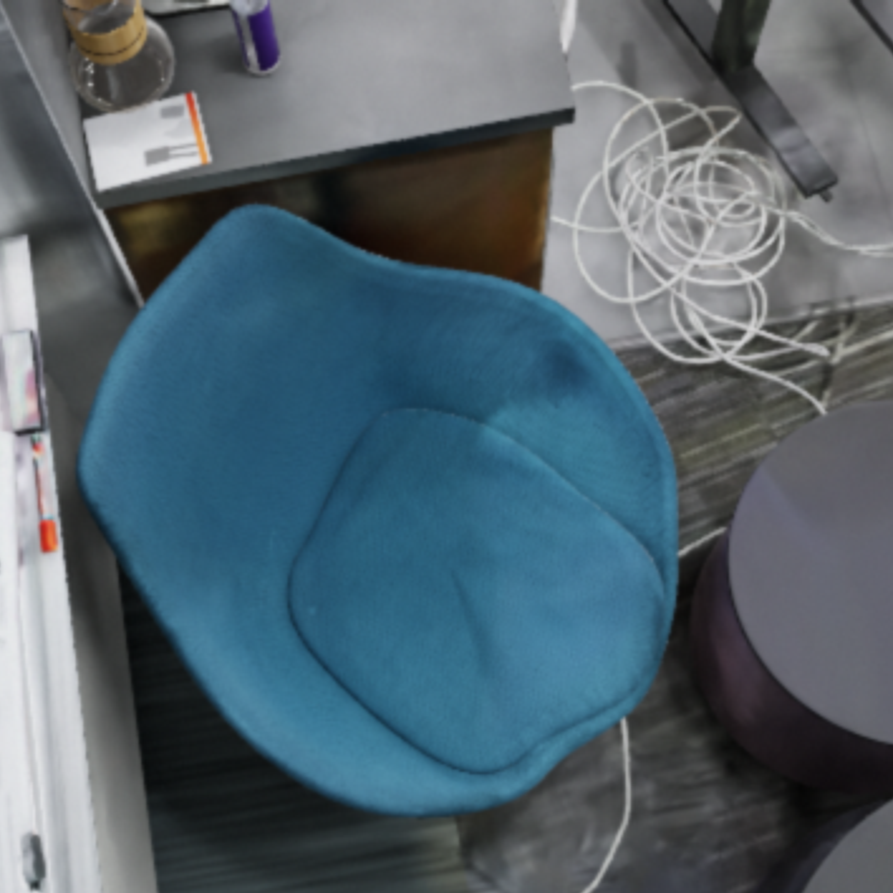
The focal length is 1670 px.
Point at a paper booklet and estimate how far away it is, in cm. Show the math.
Position in the image: (162, 145)
Opposite edges: (90, 155), (204, 127)
Apparent size = √((204 − 90)² + (155 − 127)²) = 117 px
True size ≈ 14.5 cm
Distance from the camera = focal length × true size / apparent size = 1670 × 14.5 / 117 = 207.0 cm
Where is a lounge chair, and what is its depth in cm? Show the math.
Position in the image: (467, 435)
Opposite edges: (164, 280), (610, 726)
Apparent size = √((610 − 164)² + (726 − 280)²) = 631 px
True size ≈ 85.4 cm
Distance from the camera = focal length × true size / apparent size = 1670 × 85.4 / 631 = 226.0 cm
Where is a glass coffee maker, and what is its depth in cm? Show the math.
Position in the image: (129, 56)
Opposite edges: (68, 56), (173, 56)
Apparent size = 173 − 68 = 105 px
True size ≈ 12.8 cm
Distance from the camera = focal length × true size / apparent size = 1670 × 12.8 / 105 = 203.6 cm
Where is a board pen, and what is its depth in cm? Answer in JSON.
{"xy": [39, 442], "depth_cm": 198.7}
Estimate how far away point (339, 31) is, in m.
2.099
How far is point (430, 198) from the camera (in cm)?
223.3
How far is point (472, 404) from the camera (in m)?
2.437
